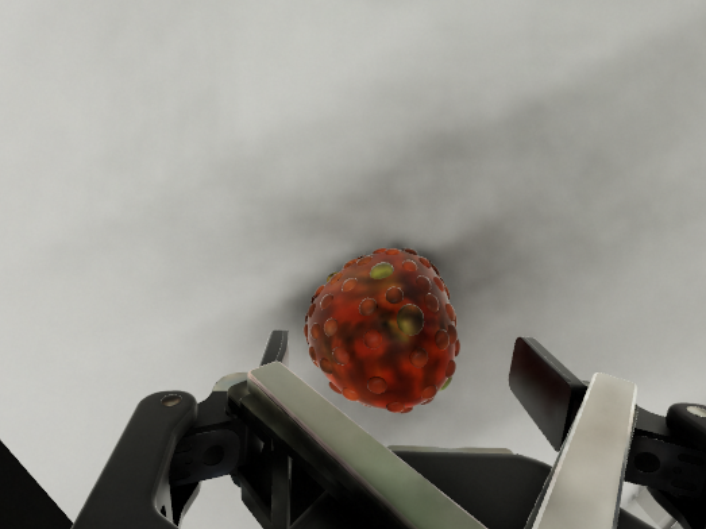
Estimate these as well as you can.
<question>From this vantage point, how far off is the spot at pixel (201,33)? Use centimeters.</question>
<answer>17.8 cm</answer>
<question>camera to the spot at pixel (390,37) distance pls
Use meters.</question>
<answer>0.184 m</answer>
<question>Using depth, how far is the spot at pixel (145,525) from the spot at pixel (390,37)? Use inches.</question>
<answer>7.4 in</answer>
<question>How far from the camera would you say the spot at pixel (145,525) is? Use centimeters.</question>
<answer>6.9 cm</answer>
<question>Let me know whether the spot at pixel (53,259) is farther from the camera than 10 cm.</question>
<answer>yep</answer>
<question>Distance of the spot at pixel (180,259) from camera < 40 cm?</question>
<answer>yep</answer>
